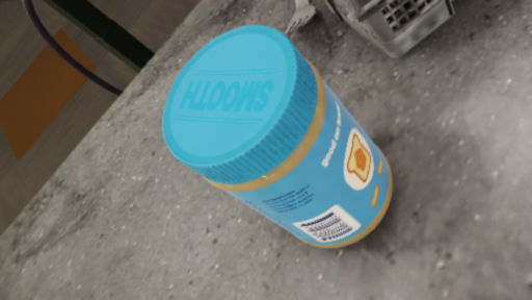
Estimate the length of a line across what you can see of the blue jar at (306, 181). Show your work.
Real span ≈ 6.6 cm
Endpoints: (272, 220), (358, 123)
Apparent span = √((358 − 272)² + (220 − 123)²) = 130 px
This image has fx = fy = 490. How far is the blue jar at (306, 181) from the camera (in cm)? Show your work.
Depth = focal length × real span / apparent span = 490 × 6.6 / 130 = 24.9 cm
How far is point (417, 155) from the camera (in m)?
0.29
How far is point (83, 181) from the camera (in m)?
0.46
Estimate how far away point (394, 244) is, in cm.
27.8
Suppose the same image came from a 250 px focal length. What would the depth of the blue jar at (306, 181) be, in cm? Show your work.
Depth = focal length × real span / apparent span = 250 × 6.6 / 130 = 12.7 cm
